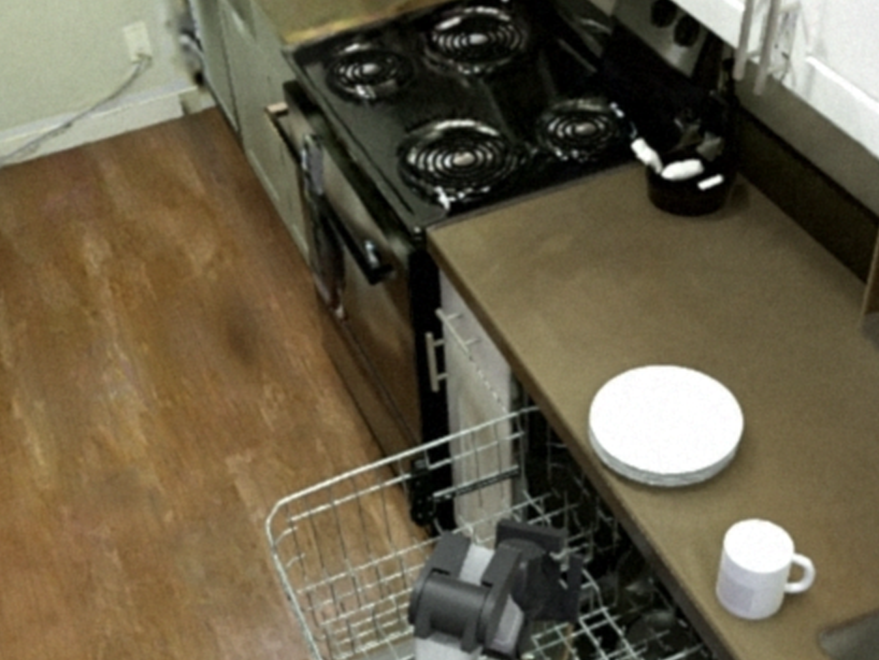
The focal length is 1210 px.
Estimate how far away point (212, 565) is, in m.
2.810
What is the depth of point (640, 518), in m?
1.617
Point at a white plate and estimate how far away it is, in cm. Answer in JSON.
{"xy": [702, 427], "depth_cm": 168.2}
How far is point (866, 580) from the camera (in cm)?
150.8
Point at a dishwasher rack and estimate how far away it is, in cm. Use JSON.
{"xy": [417, 503], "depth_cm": 201.3}
